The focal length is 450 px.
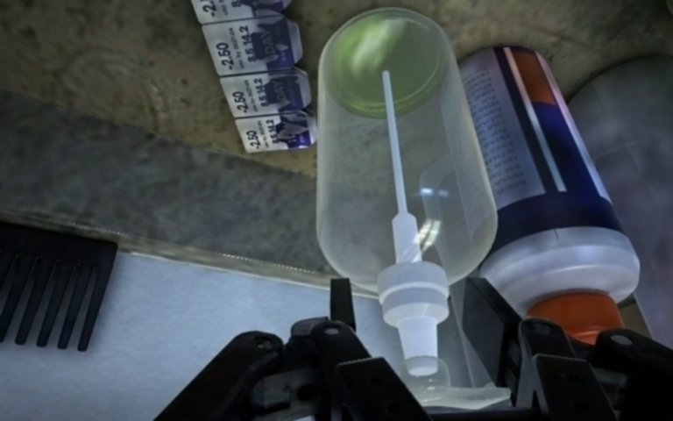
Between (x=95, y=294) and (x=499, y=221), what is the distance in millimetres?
203

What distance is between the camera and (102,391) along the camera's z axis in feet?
0.728

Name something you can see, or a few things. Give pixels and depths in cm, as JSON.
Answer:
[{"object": "black comb", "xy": [52, 243], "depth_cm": 23.6}, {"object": "blister strip", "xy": [269, 102], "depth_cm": 25.6}, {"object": "clear handwash bottle", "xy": [368, 143], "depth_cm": 17.1}]

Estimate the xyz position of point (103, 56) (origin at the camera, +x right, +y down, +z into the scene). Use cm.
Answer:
(-12.6, -8.3, 24.5)

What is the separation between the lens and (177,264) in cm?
27.4

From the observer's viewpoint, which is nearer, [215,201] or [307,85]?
[307,85]

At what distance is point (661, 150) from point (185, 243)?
250 mm

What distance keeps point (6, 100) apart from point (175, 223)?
0.387 ft

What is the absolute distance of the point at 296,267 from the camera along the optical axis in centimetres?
28.2

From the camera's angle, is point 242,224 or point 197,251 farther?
point 242,224

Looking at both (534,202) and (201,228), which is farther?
(201,228)

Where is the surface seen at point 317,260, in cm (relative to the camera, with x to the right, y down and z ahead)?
(-1.2, 3.2, 29.2)

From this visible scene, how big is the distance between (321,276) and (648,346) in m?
0.198

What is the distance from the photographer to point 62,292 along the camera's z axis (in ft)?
0.754

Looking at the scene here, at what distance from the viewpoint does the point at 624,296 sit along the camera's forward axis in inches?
7.41

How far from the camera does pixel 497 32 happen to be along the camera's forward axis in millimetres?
237

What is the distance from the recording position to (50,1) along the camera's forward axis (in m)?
0.219

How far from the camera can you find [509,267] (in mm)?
180
